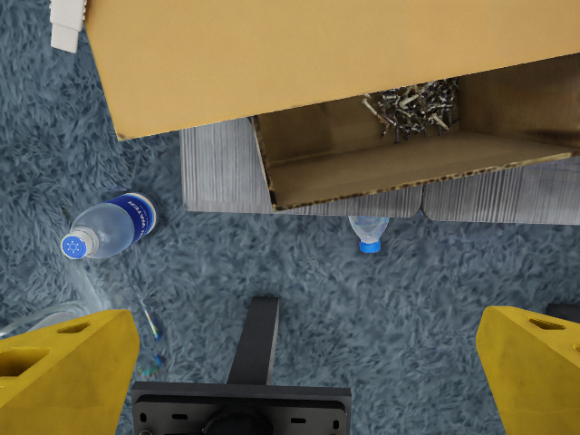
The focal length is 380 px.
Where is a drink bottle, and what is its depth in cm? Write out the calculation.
Pixel: (117, 223)
Edge pixels: (104, 201), (127, 247)
Size in the image = sqrt((127 - 104)^2 + (247 - 201)^2) = 51 px
Physical size ≈ 6.6 cm
Depth = focal length * physical size / size in the image = 380 * 6.6 / 51 = 49.2 cm
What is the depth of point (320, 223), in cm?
56.5
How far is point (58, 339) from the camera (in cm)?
7.8
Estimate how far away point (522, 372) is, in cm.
8.0
